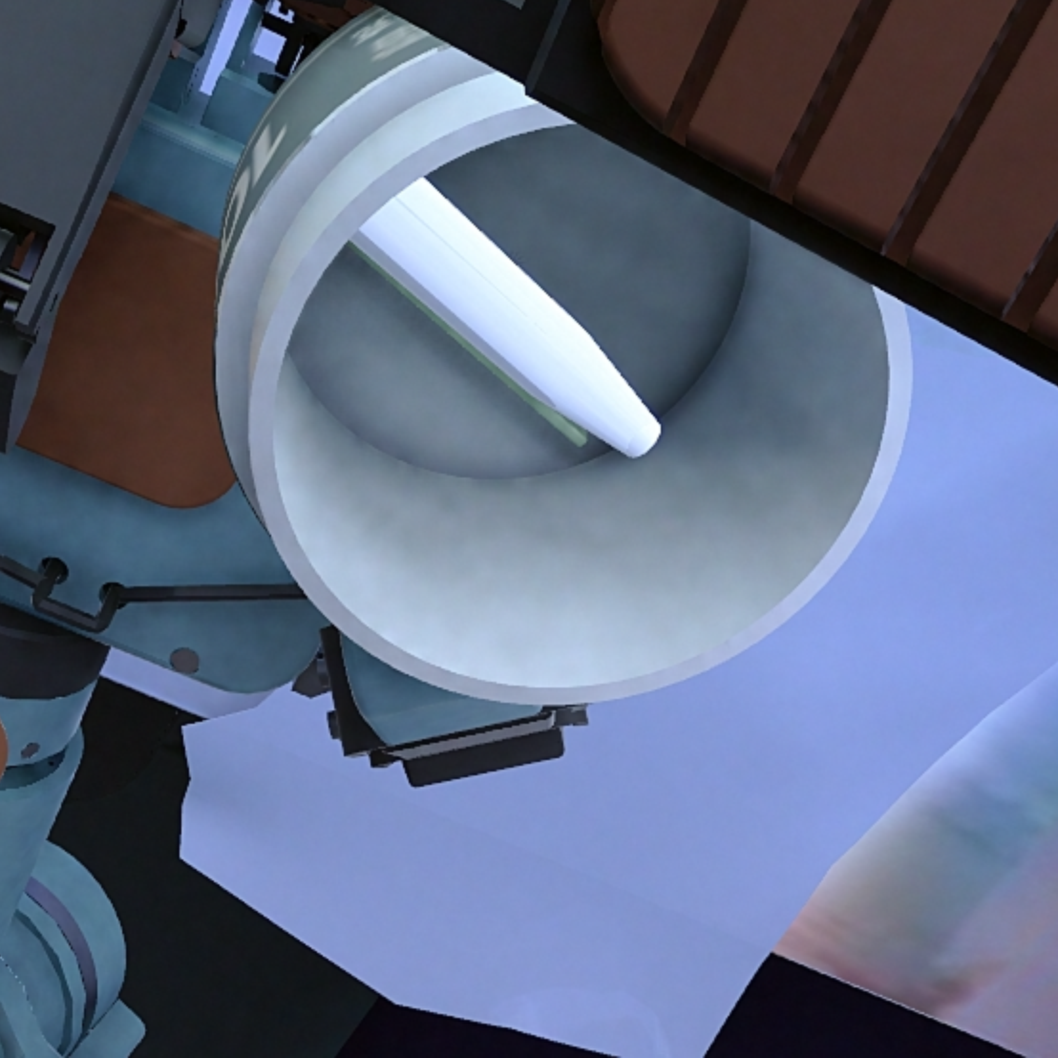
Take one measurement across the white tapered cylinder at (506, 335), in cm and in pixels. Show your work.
True size ≈ 1.0 cm
Opposite edges: (481, 362), (546, 294)
Size in pixels = sqrt((546 - 481)^2 + (362 - 294)^2) = 94 px
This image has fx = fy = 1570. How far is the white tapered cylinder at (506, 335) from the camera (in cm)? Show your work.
Depth = focal length * true size / size in pixels = 1570 * 1.0 / 94 = 16.7 cm
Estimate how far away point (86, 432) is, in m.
0.252
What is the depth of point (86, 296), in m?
0.243
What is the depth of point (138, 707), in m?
1.060
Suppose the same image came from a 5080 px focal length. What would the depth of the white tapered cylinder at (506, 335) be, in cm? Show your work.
Depth = focal length * true size / size in pixels = 5080 * 1.0 / 94 = 54.0 cm
